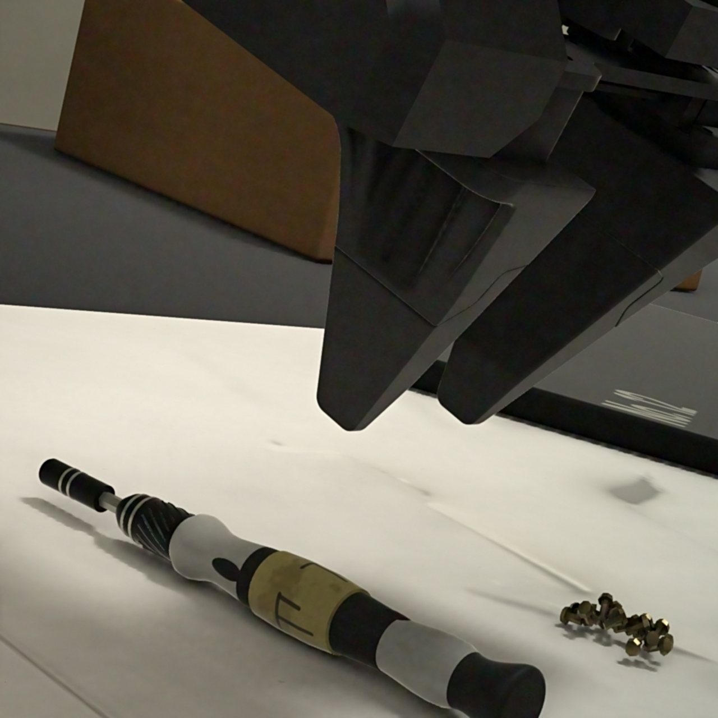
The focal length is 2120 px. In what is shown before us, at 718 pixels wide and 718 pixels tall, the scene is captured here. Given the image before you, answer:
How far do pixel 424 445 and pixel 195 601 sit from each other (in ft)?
0.64

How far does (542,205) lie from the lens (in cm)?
36.4

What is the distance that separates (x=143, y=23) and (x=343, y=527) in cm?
51.8

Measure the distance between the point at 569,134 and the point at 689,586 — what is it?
0.563ft

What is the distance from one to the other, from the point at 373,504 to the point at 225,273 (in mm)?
294

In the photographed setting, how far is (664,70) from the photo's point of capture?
0.40 metres

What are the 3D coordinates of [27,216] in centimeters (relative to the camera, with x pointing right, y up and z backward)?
(-13.4, 5.8, -86.0)

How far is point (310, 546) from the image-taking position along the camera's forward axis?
51.4 cm

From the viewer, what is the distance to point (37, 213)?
0.87m

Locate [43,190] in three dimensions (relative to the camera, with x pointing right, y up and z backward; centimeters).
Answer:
(-13.8, 7.4, -93.1)

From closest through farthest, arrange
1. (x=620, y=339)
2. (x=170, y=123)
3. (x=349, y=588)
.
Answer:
(x=349, y=588)
(x=620, y=339)
(x=170, y=123)

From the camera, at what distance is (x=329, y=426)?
63.6 centimetres

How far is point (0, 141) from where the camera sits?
104.4 centimetres

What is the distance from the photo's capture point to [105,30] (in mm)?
1024

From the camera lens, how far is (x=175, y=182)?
0.98 m

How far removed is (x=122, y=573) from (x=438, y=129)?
17.0 centimetres

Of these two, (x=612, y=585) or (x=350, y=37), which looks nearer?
(x=350, y=37)

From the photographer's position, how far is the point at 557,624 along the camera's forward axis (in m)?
0.50

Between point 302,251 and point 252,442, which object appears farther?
point 302,251

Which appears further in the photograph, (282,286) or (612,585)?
(282,286)

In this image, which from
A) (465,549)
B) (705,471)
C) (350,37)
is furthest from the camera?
(705,471)

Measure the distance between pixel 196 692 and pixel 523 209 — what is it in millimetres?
115

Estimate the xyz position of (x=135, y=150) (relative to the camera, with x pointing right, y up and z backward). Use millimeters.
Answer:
(-106, 99, -1006)
